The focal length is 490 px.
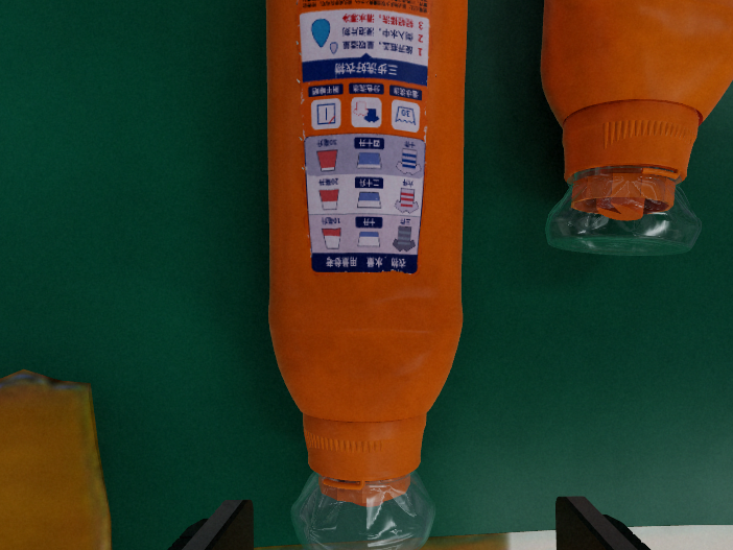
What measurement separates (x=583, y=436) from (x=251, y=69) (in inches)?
10.31

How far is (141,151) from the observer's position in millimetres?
267

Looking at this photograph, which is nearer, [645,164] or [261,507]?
[645,164]

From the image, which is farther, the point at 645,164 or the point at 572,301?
the point at 572,301

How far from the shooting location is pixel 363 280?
0.19 m

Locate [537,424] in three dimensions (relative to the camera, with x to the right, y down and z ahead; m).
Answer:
(0.090, 0.079, 0.249)

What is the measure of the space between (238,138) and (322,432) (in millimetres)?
160

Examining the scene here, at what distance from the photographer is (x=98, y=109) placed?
26.9cm

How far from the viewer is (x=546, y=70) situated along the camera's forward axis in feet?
0.74

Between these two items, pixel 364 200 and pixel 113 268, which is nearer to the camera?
pixel 364 200

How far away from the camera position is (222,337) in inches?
10.19

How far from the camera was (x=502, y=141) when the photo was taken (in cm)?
25.9

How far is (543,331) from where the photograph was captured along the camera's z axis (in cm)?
25.2

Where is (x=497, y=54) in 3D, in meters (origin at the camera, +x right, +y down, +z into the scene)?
(0.070, -0.117, 0.262)

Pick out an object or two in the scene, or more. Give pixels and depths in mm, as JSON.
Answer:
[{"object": "orange bottle", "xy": [382, 285], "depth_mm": 193}]

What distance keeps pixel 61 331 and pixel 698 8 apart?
1.071 ft

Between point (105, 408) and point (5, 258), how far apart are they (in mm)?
95

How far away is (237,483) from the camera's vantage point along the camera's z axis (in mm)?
254
